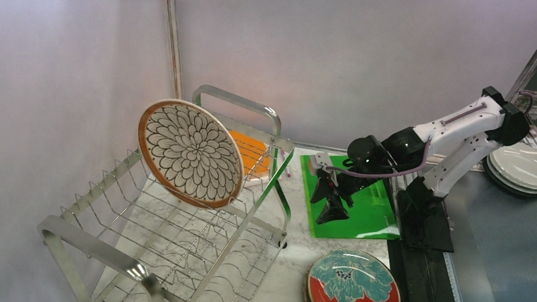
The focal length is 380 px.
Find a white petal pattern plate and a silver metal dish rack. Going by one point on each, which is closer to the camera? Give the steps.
White petal pattern plate: at (215, 174), depth ≈ 65.6 cm
Silver metal dish rack: at (152, 287), depth ≈ 49.2 cm
Compare the depths: 49.2 < 65.6
Closer to the camera: silver metal dish rack
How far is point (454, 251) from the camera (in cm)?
103.7
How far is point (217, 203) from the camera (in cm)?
65.4
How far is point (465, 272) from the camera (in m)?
0.99
